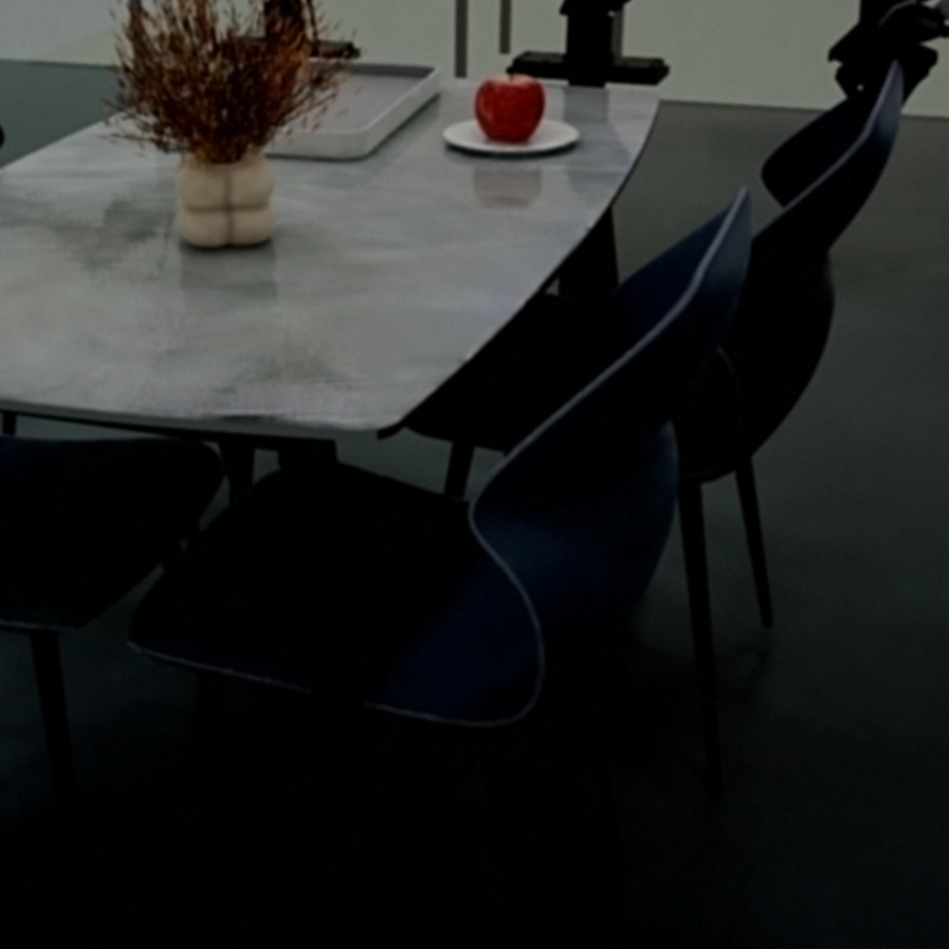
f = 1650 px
Need depth of the blue chair @ 806,177 from the camera. Roughly is fine. Tell me briefly.
Answer: I'd say 2.0 m.
Which has more distance from the camera: the red apple @ 496,109 or the red brown dried twigs @ 217,133? Tell me briefly.
Answer: Farther: the red apple
